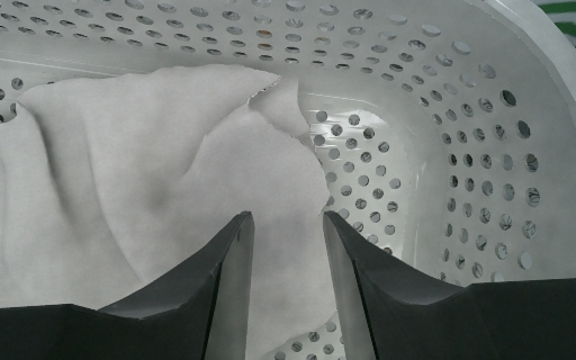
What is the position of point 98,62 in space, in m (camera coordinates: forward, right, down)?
(0.191, -0.099, -0.061)

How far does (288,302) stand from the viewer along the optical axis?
198 mm

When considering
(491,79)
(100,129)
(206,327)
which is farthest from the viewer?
(100,129)

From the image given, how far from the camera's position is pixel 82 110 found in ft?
0.59

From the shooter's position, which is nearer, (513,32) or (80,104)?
(513,32)

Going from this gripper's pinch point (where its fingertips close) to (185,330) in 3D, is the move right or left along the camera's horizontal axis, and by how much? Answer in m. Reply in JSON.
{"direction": "left", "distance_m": 0.018}

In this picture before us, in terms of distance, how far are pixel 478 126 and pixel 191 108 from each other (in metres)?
0.14

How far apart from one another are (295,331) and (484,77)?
0.492 feet

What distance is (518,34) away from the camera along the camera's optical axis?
115 millimetres

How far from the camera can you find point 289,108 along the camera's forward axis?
0.19 meters

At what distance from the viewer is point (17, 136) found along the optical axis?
0.17 m

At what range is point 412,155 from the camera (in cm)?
20.3

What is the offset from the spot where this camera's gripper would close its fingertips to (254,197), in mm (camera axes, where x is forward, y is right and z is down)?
(45, -16, -2)

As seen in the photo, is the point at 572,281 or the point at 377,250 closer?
the point at 572,281

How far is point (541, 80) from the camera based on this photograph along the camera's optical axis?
120mm

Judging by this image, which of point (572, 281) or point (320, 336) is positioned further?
point (320, 336)

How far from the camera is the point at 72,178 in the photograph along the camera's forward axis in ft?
0.63

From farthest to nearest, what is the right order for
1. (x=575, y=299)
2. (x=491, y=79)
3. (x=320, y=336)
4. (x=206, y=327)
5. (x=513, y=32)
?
1. (x=320, y=336)
2. (x=491, y=79)
3. (x=513, y=32)
4. (x=206, y=327)
5. (x=575, y=299)

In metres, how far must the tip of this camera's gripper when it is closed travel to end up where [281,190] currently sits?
0.04

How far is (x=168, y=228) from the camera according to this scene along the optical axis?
0.18 m

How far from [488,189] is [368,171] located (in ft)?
0.23

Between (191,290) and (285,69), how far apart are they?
0.458 feet

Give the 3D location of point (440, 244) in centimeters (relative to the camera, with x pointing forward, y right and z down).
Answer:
(19.3, 8.0, 3.4)

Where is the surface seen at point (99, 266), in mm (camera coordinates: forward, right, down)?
(192, -99, 45)

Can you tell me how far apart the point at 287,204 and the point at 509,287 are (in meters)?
0.15

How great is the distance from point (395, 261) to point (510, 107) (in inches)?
3.51

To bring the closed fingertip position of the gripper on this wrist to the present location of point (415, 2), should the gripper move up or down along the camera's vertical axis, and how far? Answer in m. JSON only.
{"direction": "up", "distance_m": 0.069}
